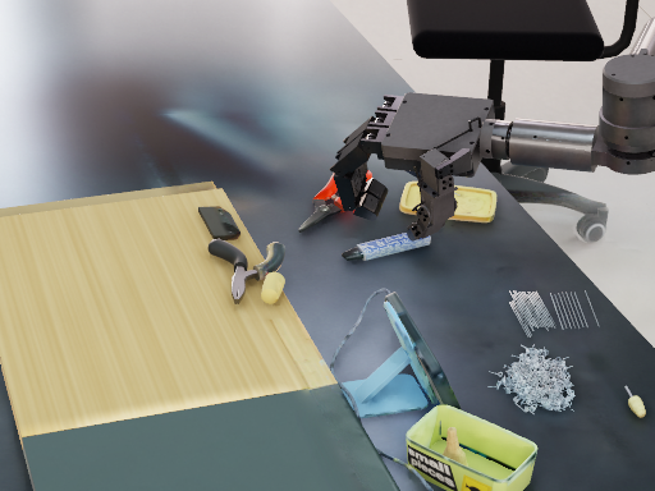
If you measured from the camera, would the black phone @ (439,385) or the blue patterned vape pen @ (366,252) be closer? The black phone is closer to the camera.
Depth to the dark grey rectangular block @ (221,221), please. The dark grey rectangular block @ (221,221) sits about 1.72 m away.
Depth to the blue phone stand @ (374,395), please. The camera is 1.47 m from the blue phone stand @ (374,395).
how much behind the spot at pixel (485,257) is the spot at pixel (484,19) Roughly 1.47 m.
